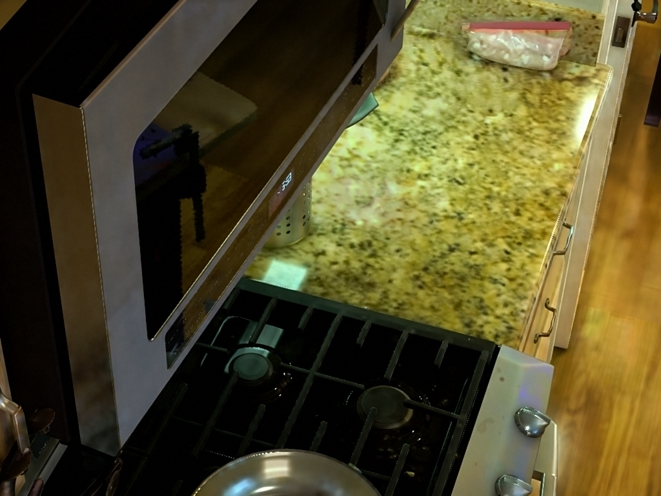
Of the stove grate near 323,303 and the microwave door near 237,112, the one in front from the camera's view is the microwave door.
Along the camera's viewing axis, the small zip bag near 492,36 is 9 feet out.
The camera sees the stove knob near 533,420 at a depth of 6 feet.
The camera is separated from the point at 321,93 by 5 feet.
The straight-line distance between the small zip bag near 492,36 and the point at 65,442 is 5 feet.
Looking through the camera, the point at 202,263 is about 4 feet away.
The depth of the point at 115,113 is 3 feet.
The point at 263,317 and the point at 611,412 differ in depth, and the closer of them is the point at 263,317.
